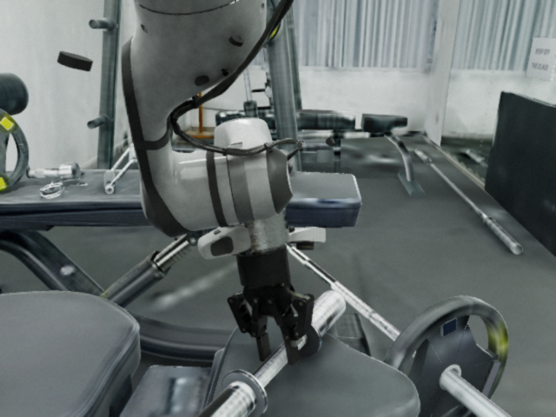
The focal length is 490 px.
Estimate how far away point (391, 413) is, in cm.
69.4
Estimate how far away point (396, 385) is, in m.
0.75
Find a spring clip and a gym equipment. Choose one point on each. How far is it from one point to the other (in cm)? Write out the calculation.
Spring clip: at (42, 193), depth: about 130.4 cm
Gym equipment: at (70, 168), depth: about 140.6 cm
Difference in the image plane: about 8.3 cm
Depth difference = 140.6 - 130.4 = 10.2 cm
Total distance = sqrt(difference in the image plane^2 + depth difference^2) = sqrt(8.3^2 + 10.2^2) = 13.2 cm
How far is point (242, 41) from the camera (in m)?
0.38
